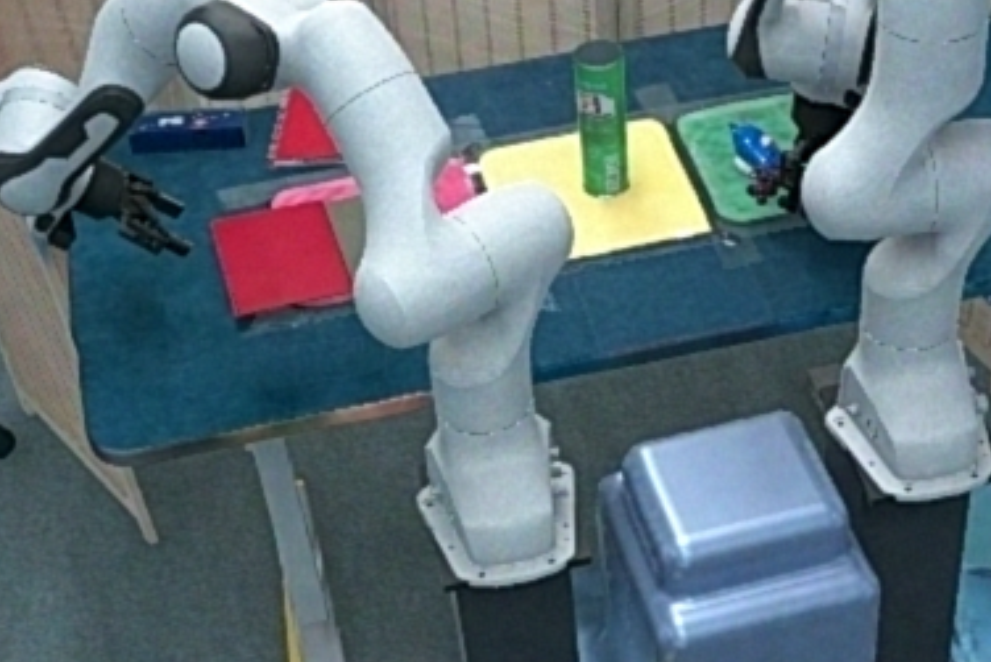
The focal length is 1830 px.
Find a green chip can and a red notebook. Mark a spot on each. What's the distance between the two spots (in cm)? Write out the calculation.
Green chip can: at (599, 149), depth ≈ 249.1 cm
Red notebook: at (291, 262), depth ≈ 247.5 cm
Gap in the image plane ≈ 44.5 cm
Depth gap = 249.1 - 247.5 = 1.6 cm
Straight-line distance = √(gap in the image plane² + depth gap²) = √(44.5² + 1.6²) = 44.5 cm
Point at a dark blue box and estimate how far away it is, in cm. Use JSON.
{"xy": [193, 120], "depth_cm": 270.0}
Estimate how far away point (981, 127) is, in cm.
193.3
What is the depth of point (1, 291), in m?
3.144
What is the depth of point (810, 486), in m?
2.094
